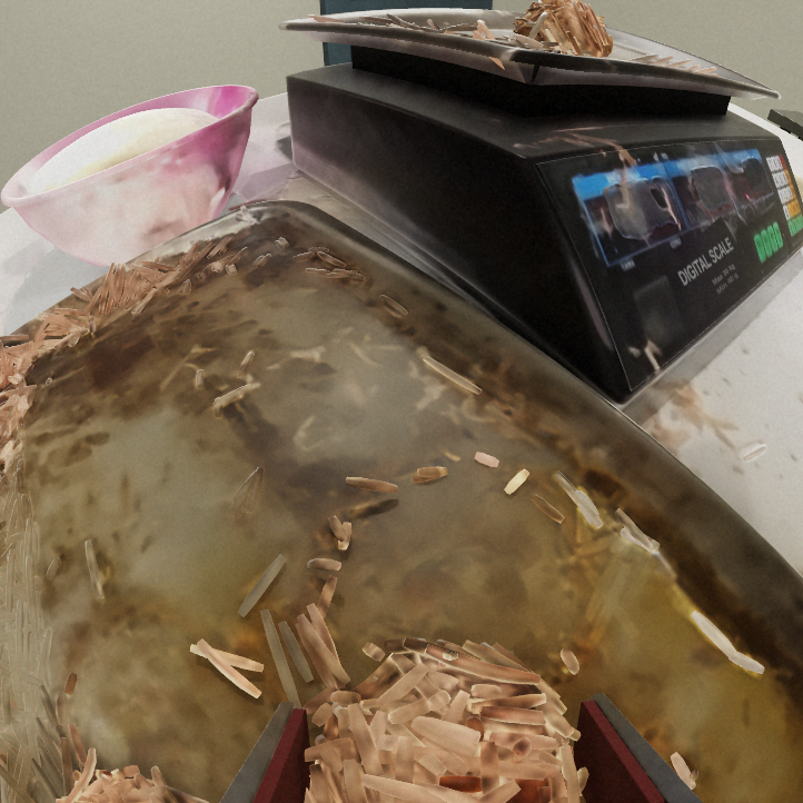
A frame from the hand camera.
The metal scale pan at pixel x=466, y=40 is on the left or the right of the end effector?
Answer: Right.
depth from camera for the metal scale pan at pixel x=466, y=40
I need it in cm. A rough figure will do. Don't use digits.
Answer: Thirteen centimetres.
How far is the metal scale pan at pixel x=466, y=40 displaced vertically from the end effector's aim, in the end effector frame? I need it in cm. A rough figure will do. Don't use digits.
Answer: Up: twenty-two centimetres.
